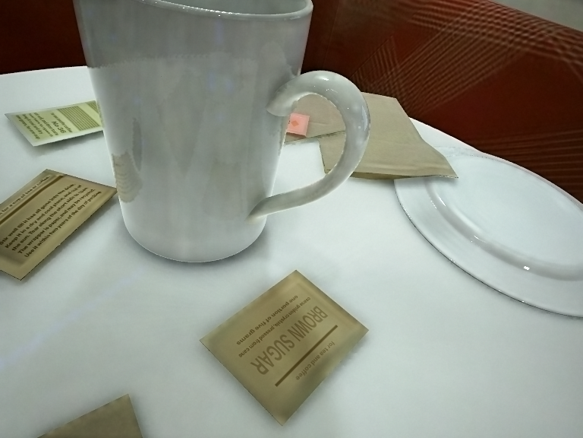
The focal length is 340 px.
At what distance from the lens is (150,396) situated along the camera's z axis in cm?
13.8

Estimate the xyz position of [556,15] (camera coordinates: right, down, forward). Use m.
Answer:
(0.674, -0.516, 0.876)

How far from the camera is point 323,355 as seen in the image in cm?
16.0

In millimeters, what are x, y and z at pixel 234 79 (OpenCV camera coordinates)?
(-19, -47, 117)

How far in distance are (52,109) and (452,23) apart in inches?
35.93

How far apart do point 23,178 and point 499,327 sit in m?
0.293

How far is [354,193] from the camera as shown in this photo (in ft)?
0.856

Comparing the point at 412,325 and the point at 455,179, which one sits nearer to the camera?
the point at 412,325

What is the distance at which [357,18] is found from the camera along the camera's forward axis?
39.84 inches

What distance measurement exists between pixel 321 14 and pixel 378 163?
920mm

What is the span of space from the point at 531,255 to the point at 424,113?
80.0 centimetres

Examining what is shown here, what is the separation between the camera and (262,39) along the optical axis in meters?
0.112

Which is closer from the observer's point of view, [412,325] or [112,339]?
[112,339]

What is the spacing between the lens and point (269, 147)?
0.153m

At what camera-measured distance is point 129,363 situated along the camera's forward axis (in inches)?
5.71

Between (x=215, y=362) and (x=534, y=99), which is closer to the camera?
(x=215, y=362)

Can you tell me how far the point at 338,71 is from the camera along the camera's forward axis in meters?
1.103

